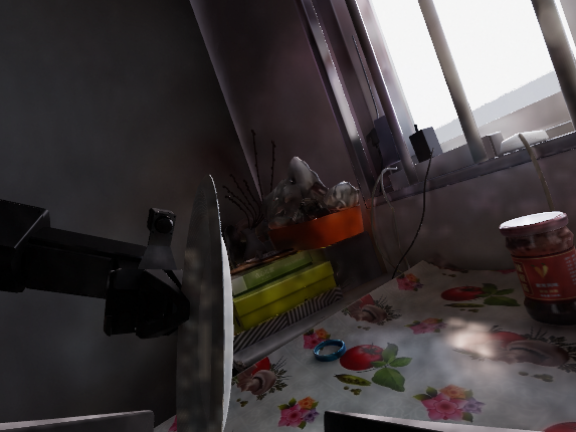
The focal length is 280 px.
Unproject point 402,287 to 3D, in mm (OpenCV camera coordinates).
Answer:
(243, 163, 637)

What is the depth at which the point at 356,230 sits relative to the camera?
2.653 ft

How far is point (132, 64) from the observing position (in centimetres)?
127.7

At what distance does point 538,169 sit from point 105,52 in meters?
1.579

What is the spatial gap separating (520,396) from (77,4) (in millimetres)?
1872

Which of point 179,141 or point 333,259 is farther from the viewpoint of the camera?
point 179,141

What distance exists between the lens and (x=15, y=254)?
29.6cm

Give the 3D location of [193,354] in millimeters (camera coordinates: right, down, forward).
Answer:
(-76, 110, 202)

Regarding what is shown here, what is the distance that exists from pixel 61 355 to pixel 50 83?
1.120 metres

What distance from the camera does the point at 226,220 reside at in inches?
52.95

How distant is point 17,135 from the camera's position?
1011 mm

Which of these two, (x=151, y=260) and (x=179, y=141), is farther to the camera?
(x=179, y=141)

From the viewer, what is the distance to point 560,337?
0.368 meters

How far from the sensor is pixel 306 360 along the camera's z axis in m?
0.475

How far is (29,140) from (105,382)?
3.377 feet

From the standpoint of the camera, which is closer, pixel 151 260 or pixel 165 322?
pixel 165 322

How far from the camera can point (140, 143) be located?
4.020 feet
